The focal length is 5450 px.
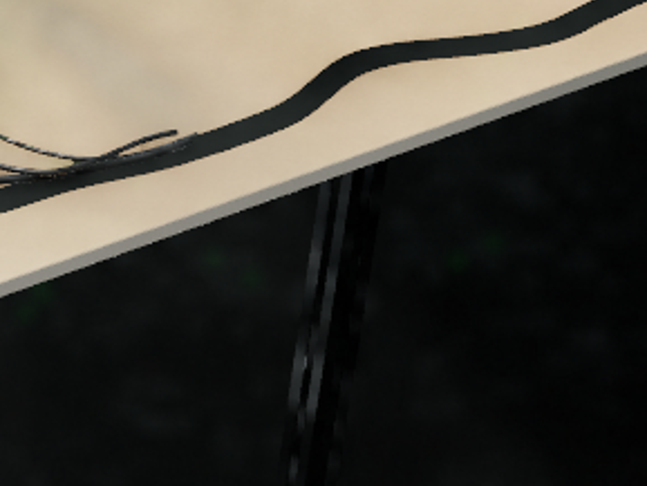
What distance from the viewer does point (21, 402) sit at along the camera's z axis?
213.31 inches

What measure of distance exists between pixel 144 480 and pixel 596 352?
1.754ft

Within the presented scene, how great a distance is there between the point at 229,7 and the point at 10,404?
847 mm

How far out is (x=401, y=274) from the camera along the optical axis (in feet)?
18.58

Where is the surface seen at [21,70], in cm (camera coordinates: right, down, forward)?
(-25.4, -14.5, 457.1)

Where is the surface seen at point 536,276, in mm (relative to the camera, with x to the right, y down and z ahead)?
(222, 35, 5689)

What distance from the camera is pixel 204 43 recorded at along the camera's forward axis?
4635 millimetres

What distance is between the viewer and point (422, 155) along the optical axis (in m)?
5.84

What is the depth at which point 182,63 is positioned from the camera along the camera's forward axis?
460.7 cm

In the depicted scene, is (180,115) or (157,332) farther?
(157,332)

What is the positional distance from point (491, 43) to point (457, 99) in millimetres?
91

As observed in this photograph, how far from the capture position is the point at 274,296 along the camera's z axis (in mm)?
5606

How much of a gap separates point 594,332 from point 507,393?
0.15m

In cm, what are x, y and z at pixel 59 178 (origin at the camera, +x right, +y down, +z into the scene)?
(-21.6, -5.3, 445.0)

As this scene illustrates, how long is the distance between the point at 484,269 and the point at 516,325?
9.6 centimetres

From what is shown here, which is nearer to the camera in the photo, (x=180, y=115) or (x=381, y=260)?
(x=180, y=115)

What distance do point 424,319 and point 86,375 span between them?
1.226ft

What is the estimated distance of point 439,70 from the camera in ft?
15.24

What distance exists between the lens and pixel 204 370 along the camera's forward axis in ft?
18.03

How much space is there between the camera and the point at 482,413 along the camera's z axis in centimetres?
549.4
